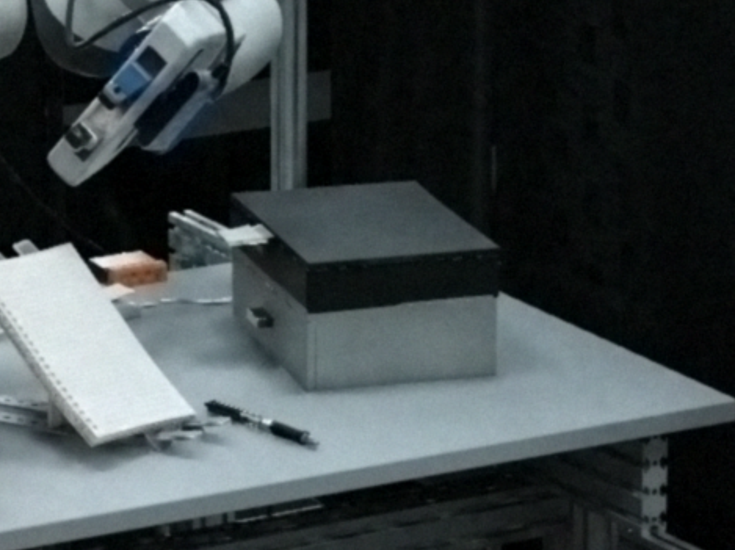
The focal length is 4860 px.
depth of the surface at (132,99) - 4.14m
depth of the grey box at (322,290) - 4.17m
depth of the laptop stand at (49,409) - 4.07m
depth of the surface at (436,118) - 5.06m
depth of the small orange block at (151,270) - 4.52m
